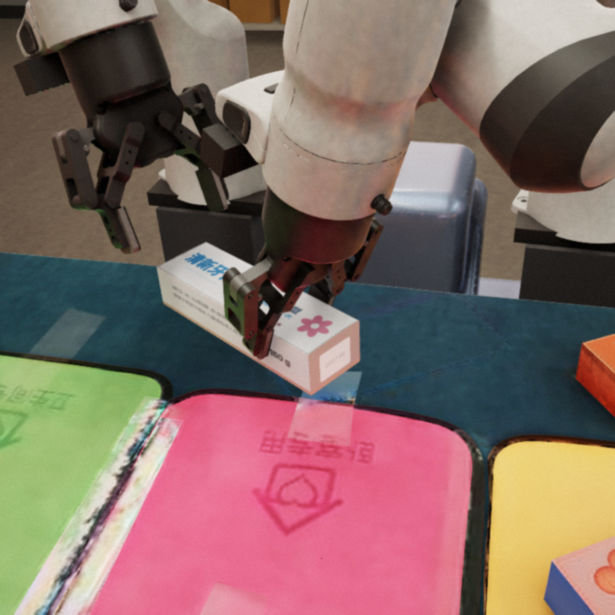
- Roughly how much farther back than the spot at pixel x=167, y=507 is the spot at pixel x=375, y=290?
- 253 mm
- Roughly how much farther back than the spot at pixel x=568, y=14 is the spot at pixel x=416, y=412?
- 314 mm
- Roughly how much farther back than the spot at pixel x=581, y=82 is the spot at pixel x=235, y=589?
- 184 mm
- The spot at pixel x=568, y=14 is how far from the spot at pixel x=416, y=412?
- 403 mm
